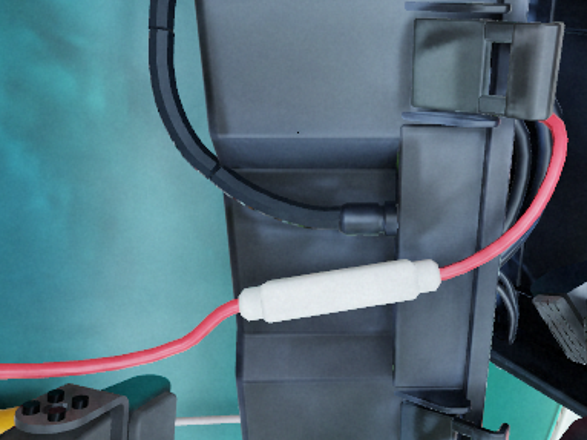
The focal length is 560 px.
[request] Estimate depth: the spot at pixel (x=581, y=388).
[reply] ~21.6 cm
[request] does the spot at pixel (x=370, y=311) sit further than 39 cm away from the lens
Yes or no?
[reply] No
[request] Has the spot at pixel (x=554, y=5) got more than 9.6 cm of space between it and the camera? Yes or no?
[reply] Yes
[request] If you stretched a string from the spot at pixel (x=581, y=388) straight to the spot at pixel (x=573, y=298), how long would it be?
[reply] ~11.2 cm
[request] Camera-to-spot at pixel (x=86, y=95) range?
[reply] ~21.8 cm
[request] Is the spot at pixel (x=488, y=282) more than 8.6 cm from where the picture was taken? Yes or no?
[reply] Yes
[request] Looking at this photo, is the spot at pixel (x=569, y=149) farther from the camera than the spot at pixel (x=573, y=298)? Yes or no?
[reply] Yes
